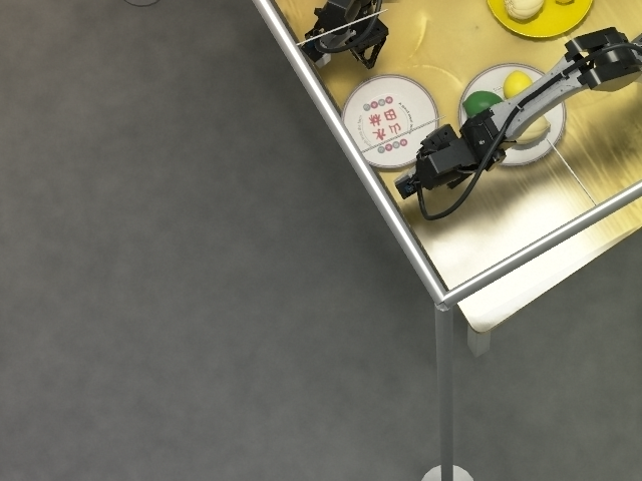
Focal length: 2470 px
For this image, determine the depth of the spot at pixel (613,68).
The depth of the spot at pixel (613,68) is 4.10 meters.
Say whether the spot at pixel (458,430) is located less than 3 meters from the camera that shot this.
No.
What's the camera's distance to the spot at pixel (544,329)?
The spot at pixel (544,329) appears at a camera distance of 5.16 meters.
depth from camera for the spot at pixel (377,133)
The range from the camera to the spot at pixel (377,133) is 4.51 meters.
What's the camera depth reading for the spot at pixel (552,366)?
From where the picture was taken, the spot at pixel (552,366) is about 5.15 meters away.
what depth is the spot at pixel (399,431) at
The spot at pixel (399,431) is at a depth of 5.13 meters.
